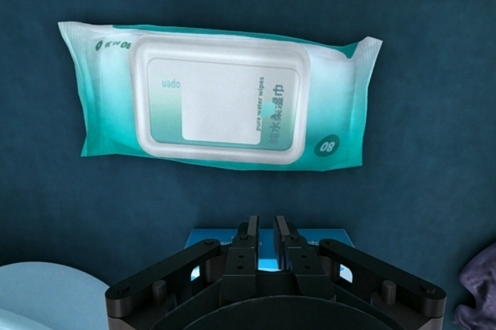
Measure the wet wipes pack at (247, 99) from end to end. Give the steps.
Real size ~ 20.0 cm
Edge pixels: (78, 91), (367, 106)
Size in the image = sqrt((367 - 78)**2 + (106 - 91)**2) = 289 px
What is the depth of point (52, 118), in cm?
20.6
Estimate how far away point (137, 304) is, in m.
0.098
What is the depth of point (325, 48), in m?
0.185
